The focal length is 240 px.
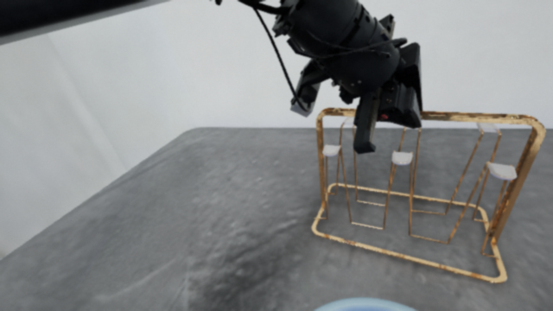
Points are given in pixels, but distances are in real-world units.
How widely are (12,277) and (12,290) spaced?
0.038m

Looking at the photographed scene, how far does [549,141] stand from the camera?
0.496 meters

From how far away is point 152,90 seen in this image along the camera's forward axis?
900 millimetres

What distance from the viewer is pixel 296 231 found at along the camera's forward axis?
1.355ft

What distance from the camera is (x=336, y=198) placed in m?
0.464

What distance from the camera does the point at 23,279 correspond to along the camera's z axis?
42.8 cm

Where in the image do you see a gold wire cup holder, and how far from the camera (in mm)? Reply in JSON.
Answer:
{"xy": [492, 230], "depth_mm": 309}

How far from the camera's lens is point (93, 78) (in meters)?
0.982

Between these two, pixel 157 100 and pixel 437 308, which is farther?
pixel 157 100

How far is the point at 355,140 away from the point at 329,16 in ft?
0.344

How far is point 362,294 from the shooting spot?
30.9cm

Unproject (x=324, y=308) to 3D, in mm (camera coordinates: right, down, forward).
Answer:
(20, 64, 101)

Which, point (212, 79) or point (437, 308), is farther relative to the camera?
point (212, 79)

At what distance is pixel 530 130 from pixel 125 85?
48.65 inches

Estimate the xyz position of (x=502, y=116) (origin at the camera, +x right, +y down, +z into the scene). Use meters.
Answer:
(0.236, -0.041, 0.252)

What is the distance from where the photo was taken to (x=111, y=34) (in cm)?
83.2

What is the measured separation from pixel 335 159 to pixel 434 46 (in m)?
0.325

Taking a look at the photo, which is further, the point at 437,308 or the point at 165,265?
the point at 165,265
